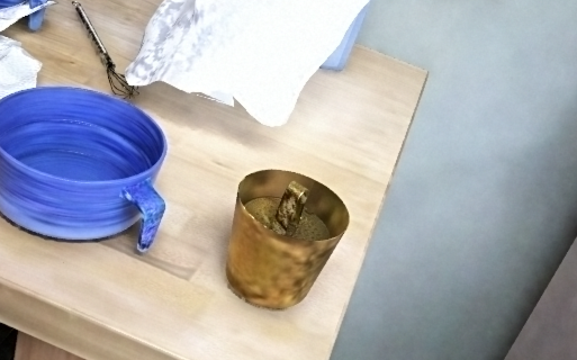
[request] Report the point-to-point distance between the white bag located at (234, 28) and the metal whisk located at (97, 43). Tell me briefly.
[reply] That's roughly 15.3 cm.
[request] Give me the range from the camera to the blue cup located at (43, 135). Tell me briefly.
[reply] Approximately 53.5 cm.
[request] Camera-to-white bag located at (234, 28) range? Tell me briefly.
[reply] I'd say 60.1 cm.
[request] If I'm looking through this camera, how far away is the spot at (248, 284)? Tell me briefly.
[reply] Somewhere near 47.1 cm.
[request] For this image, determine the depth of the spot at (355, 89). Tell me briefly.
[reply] Estimated at 78.2 cm.
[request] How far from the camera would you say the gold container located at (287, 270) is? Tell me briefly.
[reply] It's 45.7 cm away.
